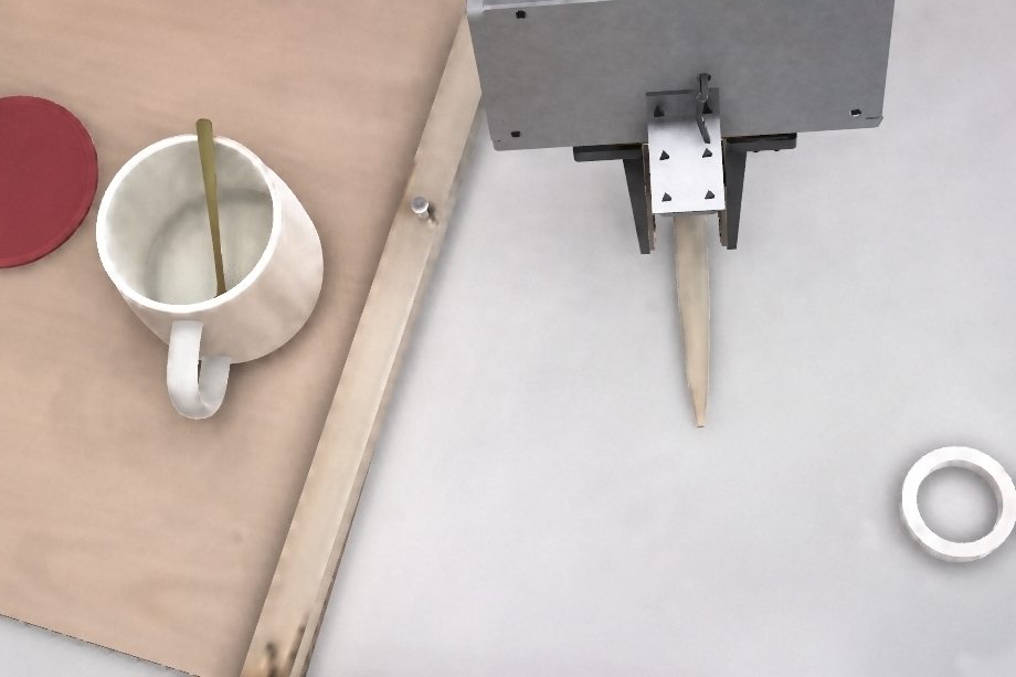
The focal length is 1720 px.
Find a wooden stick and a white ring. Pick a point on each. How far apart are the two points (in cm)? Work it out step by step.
Wooden stick: at (689, 233), depth ~ 77.2 cm
White ring: at (963, 454), depth ~ 71.9 cm
Offset across the image ~ 14.2 cm
Depth offset = 77.2 - 71.9 = 5.3 cm
Distance = sqrt(offset across the image**2 + depth offset**2) = sqrt(14.2**2 + 5.3**2) = 15.2 cm
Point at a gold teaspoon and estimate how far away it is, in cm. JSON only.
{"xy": [208, 145], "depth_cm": 73.6}
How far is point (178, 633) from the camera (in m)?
0.751
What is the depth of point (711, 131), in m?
0.649
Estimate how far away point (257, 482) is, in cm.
76.8
